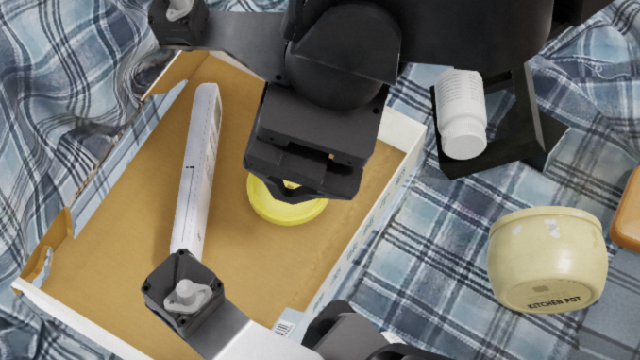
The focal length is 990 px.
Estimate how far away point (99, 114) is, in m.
0.642
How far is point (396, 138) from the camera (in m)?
0.711
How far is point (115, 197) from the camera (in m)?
0.722
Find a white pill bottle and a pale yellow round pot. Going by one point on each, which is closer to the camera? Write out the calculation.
White pill bottle: pixel (456, 96), depth ≈ 67.4 cm
Pale yellow round pot: pixel (537, 258), depth ≈ 60.6 cm
Compare the depths: 60.6 < 67.4
Closer: pale yellow round pot
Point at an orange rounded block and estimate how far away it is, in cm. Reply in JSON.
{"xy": [639, 211], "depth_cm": 66.8}
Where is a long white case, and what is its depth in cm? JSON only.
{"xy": [194, 227], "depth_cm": 66.5}
